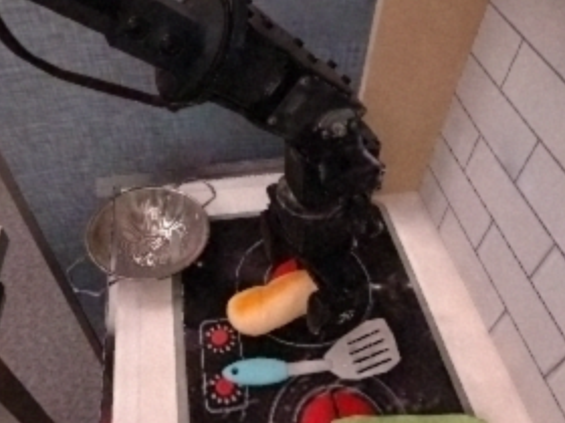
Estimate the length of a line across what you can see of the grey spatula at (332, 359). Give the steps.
Actual size ~ 10.3 cm
Opposite edges: (255, 384), (395, 340)
Size in the image = sqrt((395 - 255)**2 + (384 - 340)**2) = 147 px
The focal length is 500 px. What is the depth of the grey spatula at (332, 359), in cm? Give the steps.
Distance = focal length * actual size / size in the image = 500 * 10.3 / 147 = 35.0 cm
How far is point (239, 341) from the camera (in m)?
0.37
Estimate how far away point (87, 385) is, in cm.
100.5
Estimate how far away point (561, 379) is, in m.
0.30
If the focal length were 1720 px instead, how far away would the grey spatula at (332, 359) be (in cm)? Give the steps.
Distance = focal length * actual size / size in the image = 1720 * 10.3 / 147 = 120.5 cm
